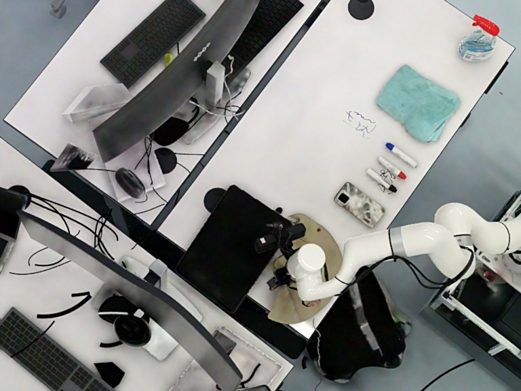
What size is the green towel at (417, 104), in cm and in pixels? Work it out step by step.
Actual size: about 23.5 cm
Edges: (385, 84), (445, 121)
Apparent size = sqrt((445 - 385)^2 + (121 - 84)^2) = 70 px
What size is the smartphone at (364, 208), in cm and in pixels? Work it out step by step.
Actual size: about 16.2 cm
Edges: (339, 190), (379, 219)
Apparent size = sqrt((379 - 339)^2 + (219 - 190)^2) = 49 px
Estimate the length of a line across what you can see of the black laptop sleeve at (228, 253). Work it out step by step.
Actual size: about 34.9 cm
Edges: (202, 293), (263, 203)
Apparent size = sqrt((263 - 202)^2 + (293 - 203)^2) = 109 px
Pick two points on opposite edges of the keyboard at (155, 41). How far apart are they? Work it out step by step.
Actual size: about 13.8 cm
Edges: (139, 23), (166, 52)
Apparent size = sqrt((166 - 139)^2 + (52 - 23)^2) = 40 px
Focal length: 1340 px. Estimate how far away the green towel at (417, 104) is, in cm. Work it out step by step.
Depth = focal length * actual size / apparent size = 1340 * 23.5 / 70 = 449.9 cm
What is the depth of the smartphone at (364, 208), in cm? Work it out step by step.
Depth = focal length * actual size / apparent size = 1340 * 16.2 / 49 = 443.0 cm
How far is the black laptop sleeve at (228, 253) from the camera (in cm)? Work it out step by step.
Depth = focal length * actual size / apparent size = 1340 * 34.9 / 109 = 429.0 cm
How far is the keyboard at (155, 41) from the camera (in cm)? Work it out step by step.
Depth = focal length * actual size / apparent size = 1340 * 13.8 / 40 = 462.3 cm
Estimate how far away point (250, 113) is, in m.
4.456
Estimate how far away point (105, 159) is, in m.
4.194
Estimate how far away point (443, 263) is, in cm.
393.7
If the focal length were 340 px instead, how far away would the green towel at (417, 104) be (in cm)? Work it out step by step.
Depth = focal length * actual size / apparent size = 340 * 23.5 / 70 = 114.1 cm
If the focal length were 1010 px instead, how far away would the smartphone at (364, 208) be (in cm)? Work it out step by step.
Depth = focal length * actual size / apparent size = 1010 * 16.2 / 49 = 333.9 cm
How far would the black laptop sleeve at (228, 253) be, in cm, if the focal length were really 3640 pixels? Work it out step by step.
Depth = focal length * actual size / apparent size = 3640 * 34.9 / 109 = 1165.5 cm
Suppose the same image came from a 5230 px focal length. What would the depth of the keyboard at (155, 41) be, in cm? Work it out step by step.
Depth = focal length * actual size / apparent size = 5230 * 13.8 / 40 = 1804.3 cm
